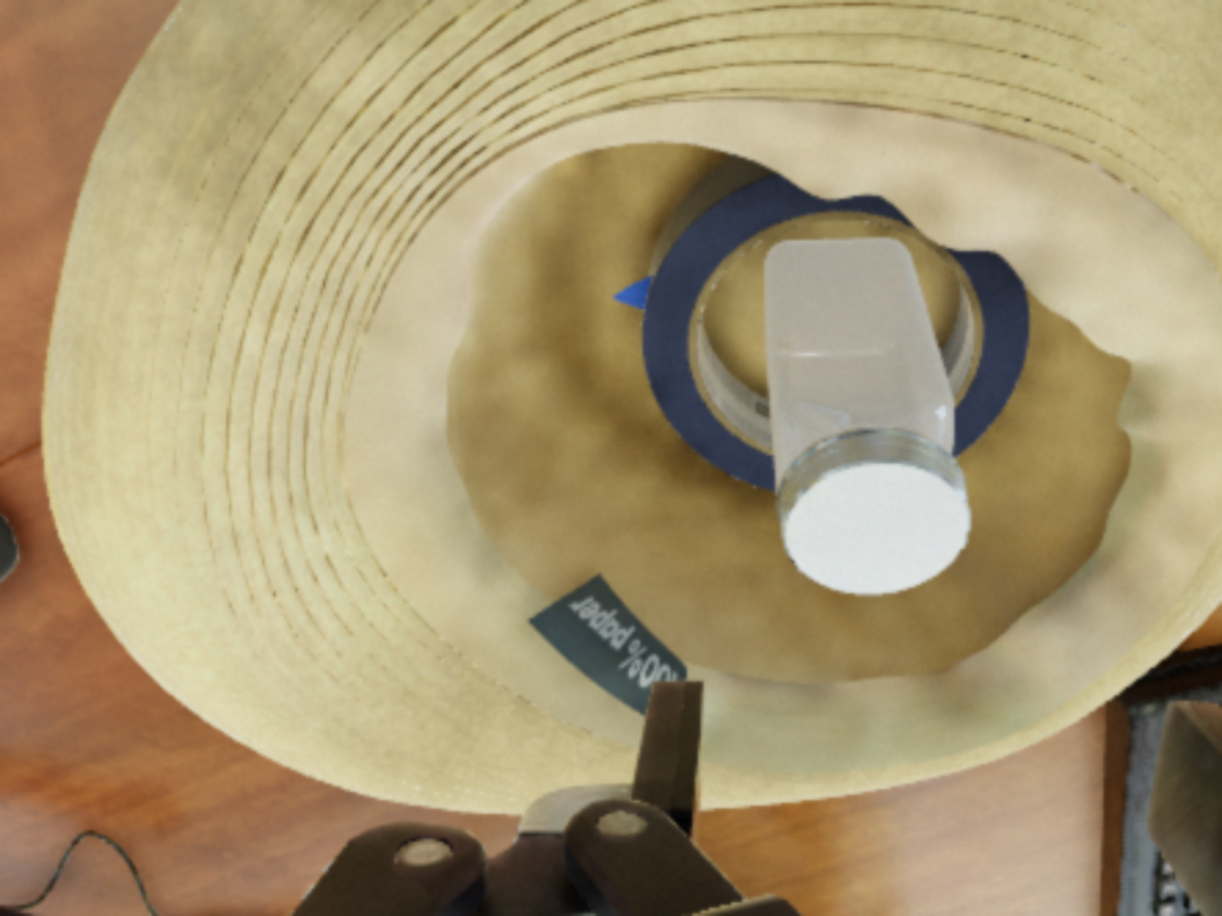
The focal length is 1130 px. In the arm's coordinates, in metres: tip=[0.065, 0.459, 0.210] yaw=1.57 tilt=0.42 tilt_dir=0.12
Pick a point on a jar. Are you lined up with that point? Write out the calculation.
Jar: at (864, 307)
Going straight down, the gripper lands at: (805, 201)
Error right in the image: about 0.013 m
Error up in the image: about -0.010 m
Image right, in the arm's axes = (cos(yaw), sin(yaw)) = (cos(1.57), sin(1.57)) = (0.001, 1.000)
Image up, in the arm's axes = (-sin(yaw), cos(yaw)) = (-1.000, 0.001)
Move = error right * image right + error up * image up = 0.013 * (0.001, 1.000) + (-0.010) * (-1.000, 0.001) = (0.010, 0.013) m
Target = tip + move = (0.065, 0.459) + (0.010, 0.013) = (0.075, 0.472) m
Length of the move = sqrt(0.010^2 + 0.013^2) = 0.016 m
Lined up (within 0.02 m)? 0.016 < 0.02, so yes
